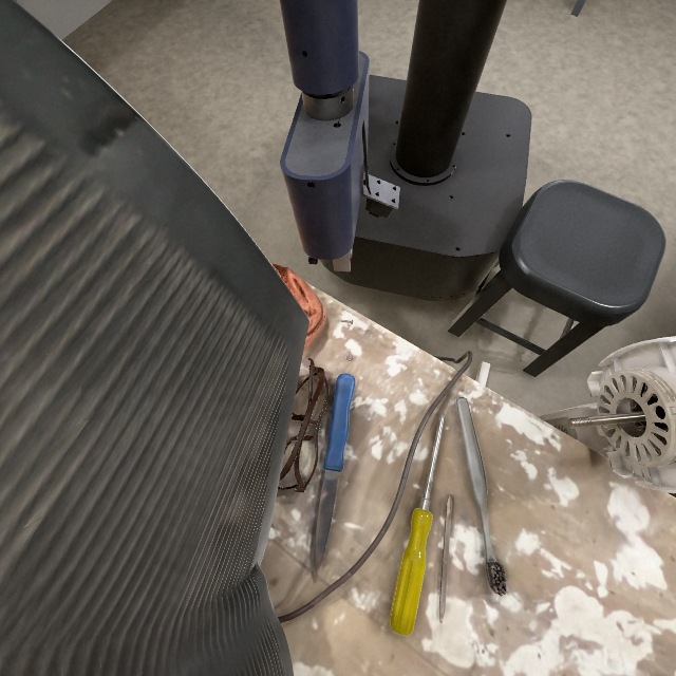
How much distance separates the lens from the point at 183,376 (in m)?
0.180

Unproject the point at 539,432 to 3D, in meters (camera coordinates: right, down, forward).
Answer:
(0.232, 0.109, 0.433)

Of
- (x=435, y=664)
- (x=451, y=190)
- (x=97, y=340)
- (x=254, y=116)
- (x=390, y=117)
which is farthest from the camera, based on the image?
(x=254, y=116)

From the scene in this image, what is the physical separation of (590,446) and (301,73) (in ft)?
1.689

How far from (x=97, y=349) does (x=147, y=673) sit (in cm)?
15.7

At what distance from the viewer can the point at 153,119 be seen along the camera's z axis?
1.688m

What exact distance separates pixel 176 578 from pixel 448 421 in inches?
12.75

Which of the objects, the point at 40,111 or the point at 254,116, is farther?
the point at 254,116

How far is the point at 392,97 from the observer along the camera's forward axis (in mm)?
1145

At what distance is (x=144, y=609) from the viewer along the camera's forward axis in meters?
0.180

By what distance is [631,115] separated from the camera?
163.4 centimetres

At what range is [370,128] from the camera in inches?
43.66

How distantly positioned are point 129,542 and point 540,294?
93.8 cm

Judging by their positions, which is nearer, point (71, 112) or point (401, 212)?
point (71, 112)

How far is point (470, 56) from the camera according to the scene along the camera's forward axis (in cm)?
72.9

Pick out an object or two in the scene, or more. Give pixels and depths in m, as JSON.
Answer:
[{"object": "blue handled knife", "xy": [334, 445], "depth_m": 0.424}, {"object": "brown eyeglasses", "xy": [304, 450], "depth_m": 0.427}, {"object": "grey toothbrush", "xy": [466, 421], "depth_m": 0.432}, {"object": "yellow handled screwdriver", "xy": [417, 540], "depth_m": 0.383}, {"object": "dark grey stool", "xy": [557, 233], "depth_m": 0.901}, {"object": "grey-brown cable", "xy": [359, 561], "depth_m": 0.357}]

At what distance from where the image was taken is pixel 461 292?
1.186m

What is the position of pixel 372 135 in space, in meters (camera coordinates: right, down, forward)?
(0.100, -0.591, 1.100)
